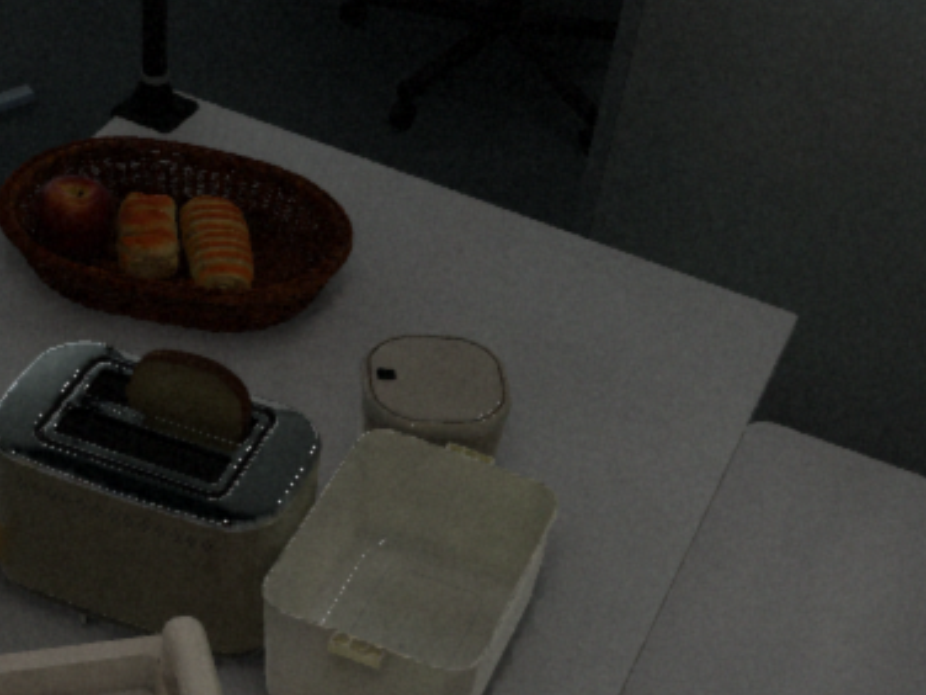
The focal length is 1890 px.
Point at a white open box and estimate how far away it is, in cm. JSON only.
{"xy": [434, 533], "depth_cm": 172.0}
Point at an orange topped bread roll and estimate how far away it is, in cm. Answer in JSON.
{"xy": [153, 237], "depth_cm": 191.0}
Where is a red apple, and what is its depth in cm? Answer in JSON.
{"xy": [75, 203], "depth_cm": 188.4}
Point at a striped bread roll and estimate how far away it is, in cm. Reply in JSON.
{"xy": [230, 264], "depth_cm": 190.7}
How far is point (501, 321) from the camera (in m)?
2.011
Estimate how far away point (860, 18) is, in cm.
252.3
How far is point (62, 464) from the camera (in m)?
1.489
